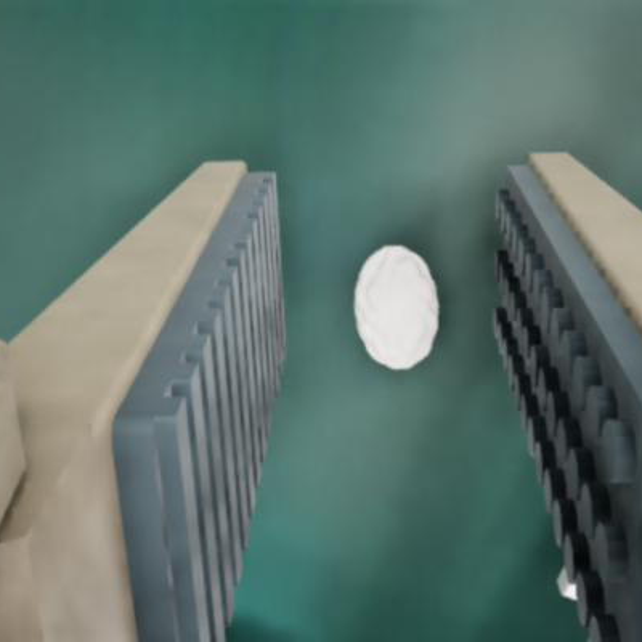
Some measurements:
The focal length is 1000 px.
In order to align with pixel (129, 65), should the arm translate left or right? Answer: left
To point the jaws dead-on at the white scrap @ (394, 325), how much should they move horizontally and vertically in the gripper's own frame in millimetres? Number only. Count right and up as positive. Answer: [1, -10]
Report the horizontal and vertical correction that brings the gripper in line with pixel (422, 527). Use millimetres. Number only. Use signs: + is right and up. Answer: [5, -37]
Where do I need to move, side to side and up and down, to be pointing at pixel (323, 410) in millimetres? Number only. Use signs: + is right and up. Answer: [-7, -22]
